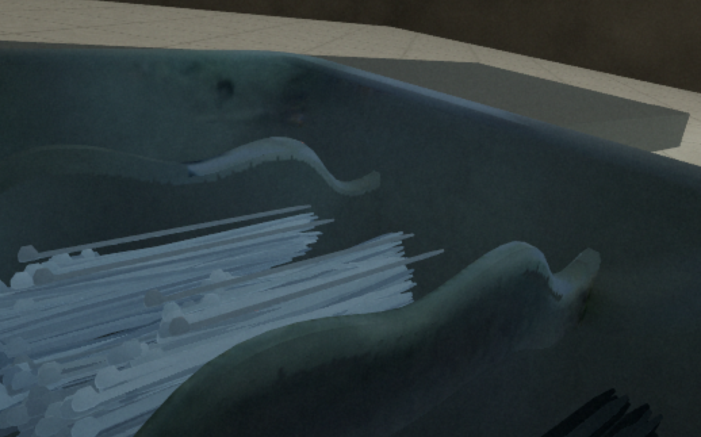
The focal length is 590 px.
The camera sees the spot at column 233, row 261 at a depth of 20.8cm.
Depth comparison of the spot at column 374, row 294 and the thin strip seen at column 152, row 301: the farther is the spot at column 374, row 294.
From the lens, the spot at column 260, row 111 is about 38.3cm away.
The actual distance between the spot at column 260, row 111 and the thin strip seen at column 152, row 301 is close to 23.7cm.
